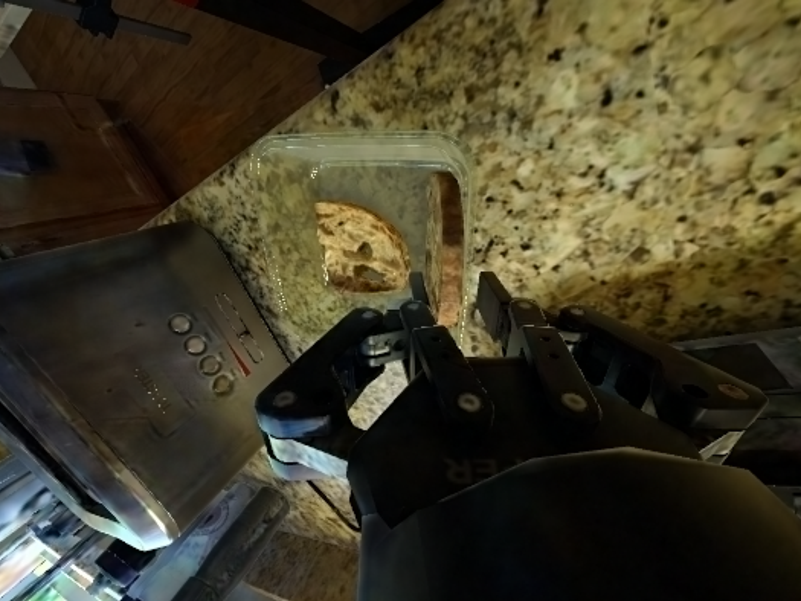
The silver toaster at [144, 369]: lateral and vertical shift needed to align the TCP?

23.8 cm left / 9.6 cm down

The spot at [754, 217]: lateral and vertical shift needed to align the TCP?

17.4 cm right / 3.3 cm up

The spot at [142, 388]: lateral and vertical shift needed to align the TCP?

23.7 cm left / 10.7 cm down

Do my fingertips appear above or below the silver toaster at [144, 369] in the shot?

Above

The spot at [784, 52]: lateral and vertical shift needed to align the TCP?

15.6 cm right / 10.9 cm up

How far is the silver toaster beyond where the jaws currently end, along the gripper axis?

About 4.9 cm

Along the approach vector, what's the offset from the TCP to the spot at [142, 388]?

About 3.9 cm

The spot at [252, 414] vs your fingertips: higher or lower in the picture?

Lower

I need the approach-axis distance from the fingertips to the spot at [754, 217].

About 2.1 cm

